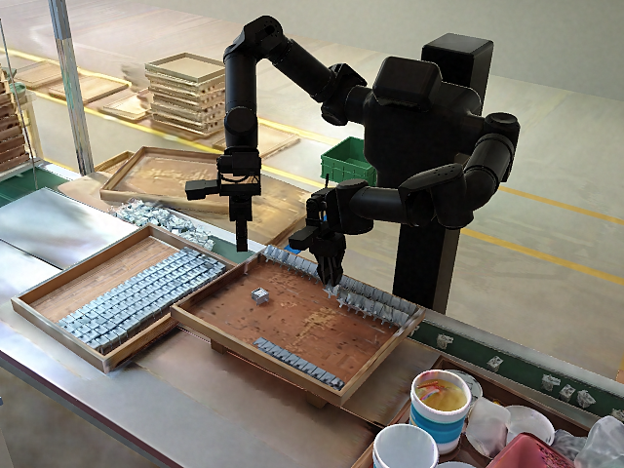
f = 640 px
[INFO] farther object (the plastic bag at (494, 426) | point (453, 133)): Point (453, 133).
[INFO] distance from camera to point (110, 285): 185 cm.
[INFO] farther from camera (point (409, 136) vs point (167, 265)): Point (167, 265).
[INFO] point-to-point distance the plastic bag at (494, 426)–point (110, 285): 111 cm.
[INFO] real distance point (333, 113) to point (409, 136): 23 cm.
[INFO] point (333, 113) z-depth: 173 cm.
[INFO] distance from camera to point (300, 298): 168 cm.
[INFO] depth to point (249, 114): 146 cm.
